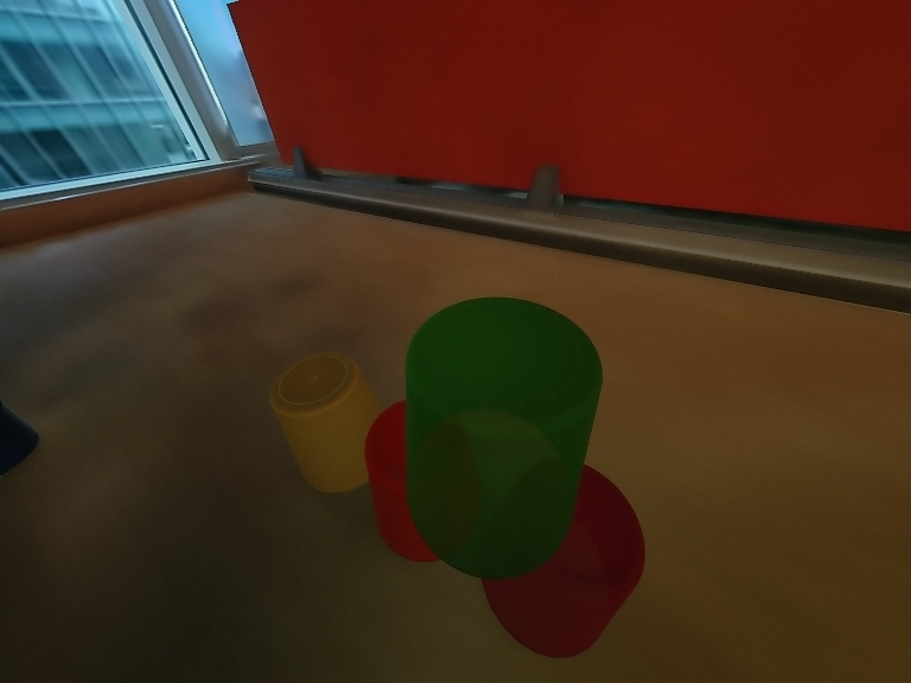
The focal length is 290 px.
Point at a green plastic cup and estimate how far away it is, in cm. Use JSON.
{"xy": [510, 435], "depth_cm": 6.2}
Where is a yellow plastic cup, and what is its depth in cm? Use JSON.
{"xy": [322, 391], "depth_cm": 17.5}
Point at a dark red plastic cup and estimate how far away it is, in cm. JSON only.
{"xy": [583, 573], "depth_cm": 10.6}
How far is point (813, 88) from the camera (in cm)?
32.4
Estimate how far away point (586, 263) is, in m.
0.47
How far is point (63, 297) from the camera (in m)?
0.44
